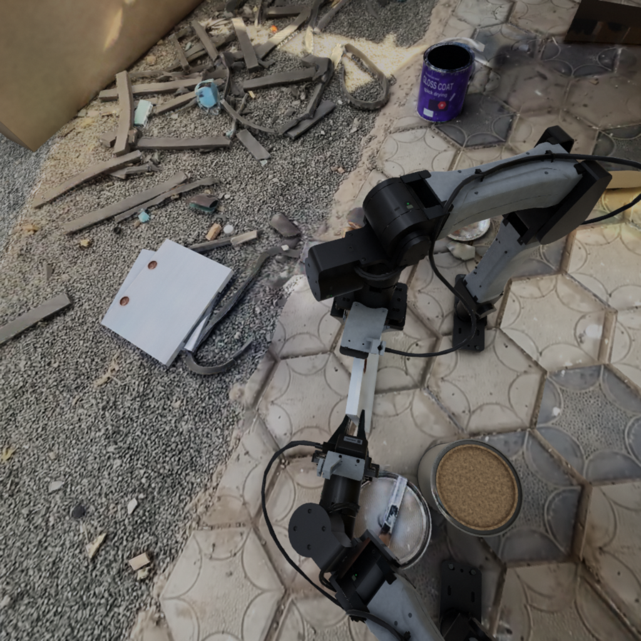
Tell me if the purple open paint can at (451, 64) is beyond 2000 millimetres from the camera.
no
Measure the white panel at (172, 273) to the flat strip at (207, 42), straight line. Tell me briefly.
Somewhere around 1096 millimetres.
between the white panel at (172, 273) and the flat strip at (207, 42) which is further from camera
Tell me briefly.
the flat strip
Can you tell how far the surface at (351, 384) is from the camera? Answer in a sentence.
Its depth is about 532 millimetres.
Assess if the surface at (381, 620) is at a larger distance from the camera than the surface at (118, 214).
no
